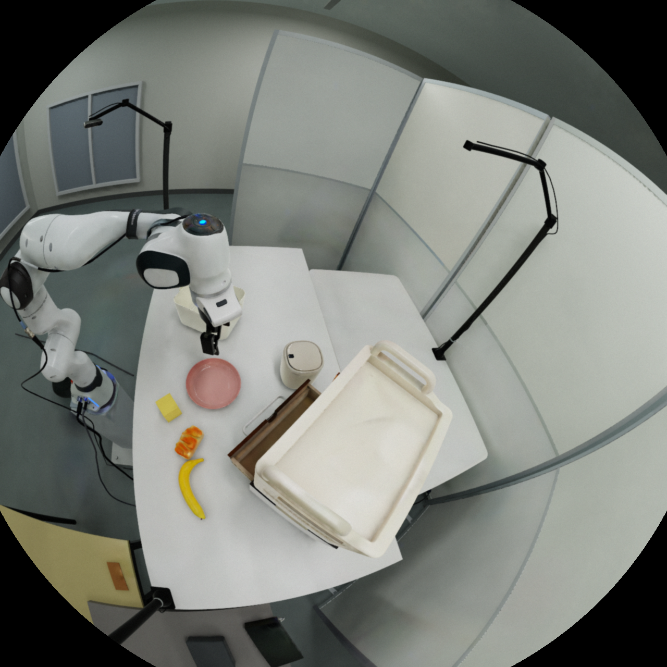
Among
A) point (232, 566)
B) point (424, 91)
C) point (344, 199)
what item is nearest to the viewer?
point (232, 566)

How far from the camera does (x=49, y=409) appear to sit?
0.971 m

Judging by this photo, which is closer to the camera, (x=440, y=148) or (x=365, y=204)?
(x=440, y=148)

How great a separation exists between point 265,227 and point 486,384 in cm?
178.4

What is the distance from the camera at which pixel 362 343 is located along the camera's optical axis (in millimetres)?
1174

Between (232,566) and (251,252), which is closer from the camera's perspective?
(232,566)

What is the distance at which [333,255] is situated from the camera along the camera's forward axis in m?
2.208

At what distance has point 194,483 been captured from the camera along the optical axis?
61.8cm

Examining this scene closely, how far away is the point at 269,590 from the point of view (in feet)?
1.549

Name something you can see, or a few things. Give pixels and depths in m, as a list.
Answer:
- yellow banana [184,469]: 0.609 m
- flat black box [272,621]: 0.397 m
- beige lidded bin [303,355]: 0.864 m
- pink plate [219,381]: 0.851 m

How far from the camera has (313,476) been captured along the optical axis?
1.221 feet

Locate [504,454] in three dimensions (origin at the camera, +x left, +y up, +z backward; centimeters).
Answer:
(-80.9, -57.2, -95.7)

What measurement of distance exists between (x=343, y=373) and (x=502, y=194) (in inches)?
42.52

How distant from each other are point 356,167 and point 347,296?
1015 mm

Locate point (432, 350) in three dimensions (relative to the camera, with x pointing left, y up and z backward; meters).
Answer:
(-0.514, -0.090, -1.281)

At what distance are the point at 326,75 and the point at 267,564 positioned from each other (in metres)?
2.248

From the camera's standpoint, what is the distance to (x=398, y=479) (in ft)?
1.322

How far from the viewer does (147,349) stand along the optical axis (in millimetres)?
824
